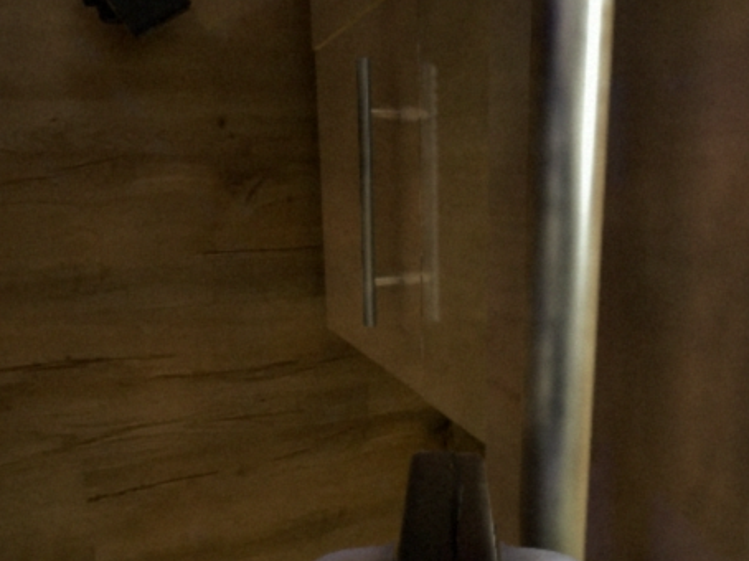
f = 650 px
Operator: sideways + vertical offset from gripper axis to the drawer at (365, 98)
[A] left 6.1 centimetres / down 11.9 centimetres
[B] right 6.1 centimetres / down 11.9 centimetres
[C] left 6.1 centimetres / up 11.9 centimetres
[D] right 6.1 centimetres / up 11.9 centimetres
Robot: C
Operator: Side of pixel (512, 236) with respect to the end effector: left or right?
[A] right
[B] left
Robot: A
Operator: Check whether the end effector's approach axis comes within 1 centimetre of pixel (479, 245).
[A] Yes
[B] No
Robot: B
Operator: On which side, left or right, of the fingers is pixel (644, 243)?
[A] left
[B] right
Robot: B
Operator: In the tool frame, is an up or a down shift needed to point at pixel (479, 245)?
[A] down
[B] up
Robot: B
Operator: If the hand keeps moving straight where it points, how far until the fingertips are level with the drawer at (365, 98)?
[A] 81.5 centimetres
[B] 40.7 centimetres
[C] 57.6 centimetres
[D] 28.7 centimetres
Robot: B
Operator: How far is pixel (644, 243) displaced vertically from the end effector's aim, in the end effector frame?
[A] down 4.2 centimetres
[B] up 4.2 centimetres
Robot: B
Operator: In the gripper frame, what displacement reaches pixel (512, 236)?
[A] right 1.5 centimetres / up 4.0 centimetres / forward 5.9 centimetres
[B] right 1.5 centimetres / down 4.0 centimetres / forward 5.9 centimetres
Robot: A
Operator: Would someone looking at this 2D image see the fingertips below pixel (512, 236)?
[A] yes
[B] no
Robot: A
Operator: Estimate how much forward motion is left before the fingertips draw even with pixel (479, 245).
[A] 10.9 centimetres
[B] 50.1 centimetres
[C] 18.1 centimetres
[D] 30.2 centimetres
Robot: D
